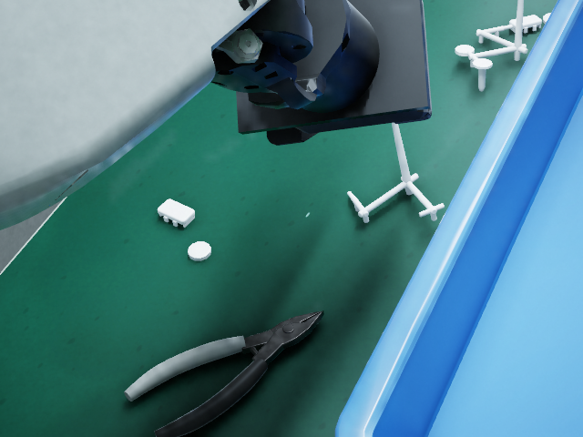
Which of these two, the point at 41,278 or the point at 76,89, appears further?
the point at 41,278

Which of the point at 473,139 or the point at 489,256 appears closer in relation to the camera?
the point at 489,256

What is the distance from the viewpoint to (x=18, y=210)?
14.48 inches

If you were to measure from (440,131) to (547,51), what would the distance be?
0.353 ft

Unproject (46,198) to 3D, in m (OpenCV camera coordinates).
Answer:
(-0.086, -0.007, 0.374)

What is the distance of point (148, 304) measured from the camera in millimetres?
658

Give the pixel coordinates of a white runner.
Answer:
[413,189]

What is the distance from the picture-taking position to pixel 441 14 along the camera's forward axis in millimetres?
858

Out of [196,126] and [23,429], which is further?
[196,126]

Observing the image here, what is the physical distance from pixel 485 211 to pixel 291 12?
0.224m

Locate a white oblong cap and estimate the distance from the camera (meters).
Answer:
(182,211), 0.705 meters

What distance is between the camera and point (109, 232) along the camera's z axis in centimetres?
70.7

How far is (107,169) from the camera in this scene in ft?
2.472

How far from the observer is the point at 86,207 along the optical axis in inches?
28.63

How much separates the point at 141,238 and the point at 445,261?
23.4cm

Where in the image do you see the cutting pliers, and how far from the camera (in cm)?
(194,356), 61.2 cm

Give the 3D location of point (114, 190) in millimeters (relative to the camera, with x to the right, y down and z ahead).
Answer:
(-123, -19, 737)

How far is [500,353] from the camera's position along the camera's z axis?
59.7 cm

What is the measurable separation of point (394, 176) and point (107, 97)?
388 mm

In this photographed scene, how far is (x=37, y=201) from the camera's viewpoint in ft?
1.209
